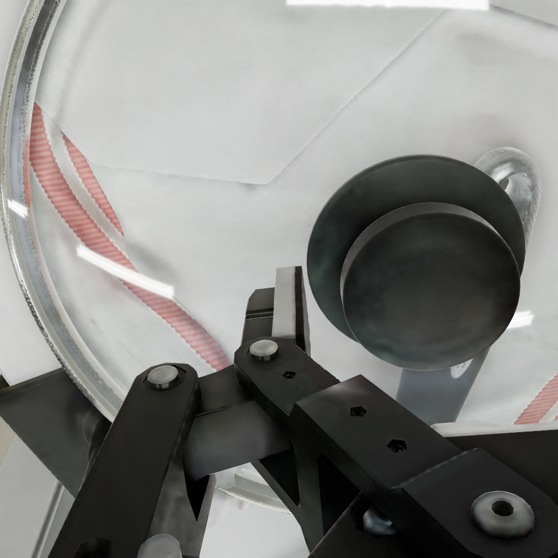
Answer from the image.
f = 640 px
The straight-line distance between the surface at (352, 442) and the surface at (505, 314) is 0.086 metres.
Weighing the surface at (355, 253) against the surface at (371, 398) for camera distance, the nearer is the surface at (371, 398).
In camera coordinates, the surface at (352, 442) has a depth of 0.087 metres.
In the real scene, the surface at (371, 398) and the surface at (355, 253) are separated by 0.066 metres, point to point.
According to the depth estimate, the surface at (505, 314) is 0.158 metres from the camera.
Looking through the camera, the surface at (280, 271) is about 0.154 metres away.
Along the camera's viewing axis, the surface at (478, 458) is 0.078 metres out.
